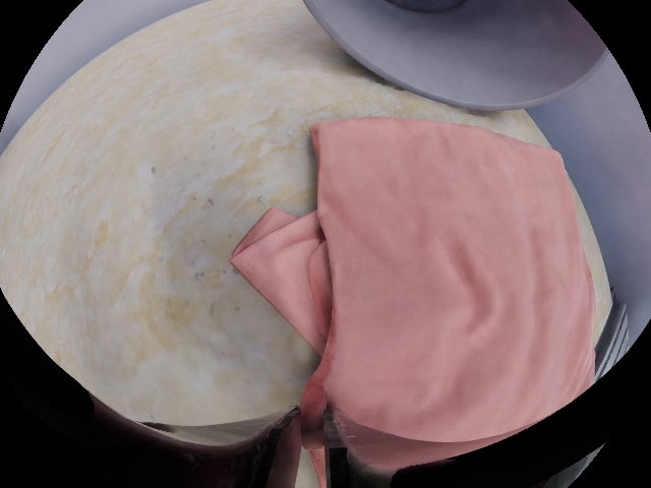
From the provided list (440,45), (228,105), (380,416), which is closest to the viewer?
(380,416)

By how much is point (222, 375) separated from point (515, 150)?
23.9 cm

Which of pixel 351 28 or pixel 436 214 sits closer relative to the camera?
pixel 436 214

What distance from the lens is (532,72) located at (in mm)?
115

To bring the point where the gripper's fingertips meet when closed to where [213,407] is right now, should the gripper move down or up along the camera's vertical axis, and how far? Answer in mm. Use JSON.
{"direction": "down", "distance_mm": 22}

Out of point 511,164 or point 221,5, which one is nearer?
point 511,164

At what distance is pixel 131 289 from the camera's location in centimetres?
10.3

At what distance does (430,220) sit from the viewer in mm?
98

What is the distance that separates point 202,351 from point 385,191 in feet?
0.39

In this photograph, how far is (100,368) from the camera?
0.283ft

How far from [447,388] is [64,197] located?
0.30m

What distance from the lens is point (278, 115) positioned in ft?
0.46

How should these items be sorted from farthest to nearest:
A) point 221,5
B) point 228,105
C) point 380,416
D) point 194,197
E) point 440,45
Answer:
point 221,5 > point 440,45 > point 228,105 > point 194,197 > point 380,416

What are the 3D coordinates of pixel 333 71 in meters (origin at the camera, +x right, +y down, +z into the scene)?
(0.006, -0.141, 0.158)

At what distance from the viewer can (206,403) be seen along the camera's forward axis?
9.2cm

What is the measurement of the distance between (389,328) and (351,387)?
2.8cm

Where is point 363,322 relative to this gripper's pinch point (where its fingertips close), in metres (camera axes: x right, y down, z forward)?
(0.019, -0.032, 0.005)

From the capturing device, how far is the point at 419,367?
81mm

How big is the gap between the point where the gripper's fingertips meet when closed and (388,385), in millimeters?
31

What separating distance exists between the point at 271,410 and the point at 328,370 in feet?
0.14

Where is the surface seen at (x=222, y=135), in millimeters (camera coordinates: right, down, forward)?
(-67, -71, 134)

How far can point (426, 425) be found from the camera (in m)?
0.07

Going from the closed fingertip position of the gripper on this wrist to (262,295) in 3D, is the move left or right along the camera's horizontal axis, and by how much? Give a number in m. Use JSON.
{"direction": "left", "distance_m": 0.025}

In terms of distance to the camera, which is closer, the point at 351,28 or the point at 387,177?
the point at 387,177

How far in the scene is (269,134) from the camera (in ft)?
0.44

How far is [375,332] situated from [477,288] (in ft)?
0.17

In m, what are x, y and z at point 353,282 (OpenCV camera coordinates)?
(0.011, 0.015, 0.089)
